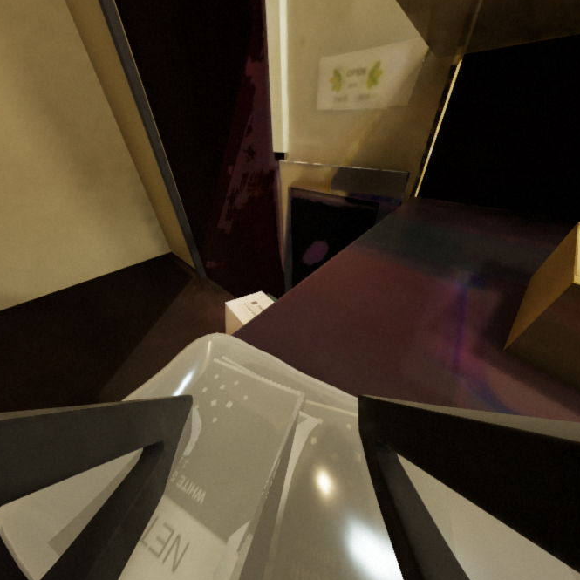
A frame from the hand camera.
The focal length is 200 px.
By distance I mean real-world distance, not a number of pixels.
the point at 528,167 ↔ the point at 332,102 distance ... 38.3 centimeters
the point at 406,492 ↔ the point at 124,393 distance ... 119.2 centimeters
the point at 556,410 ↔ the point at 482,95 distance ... 45.6 centimeters
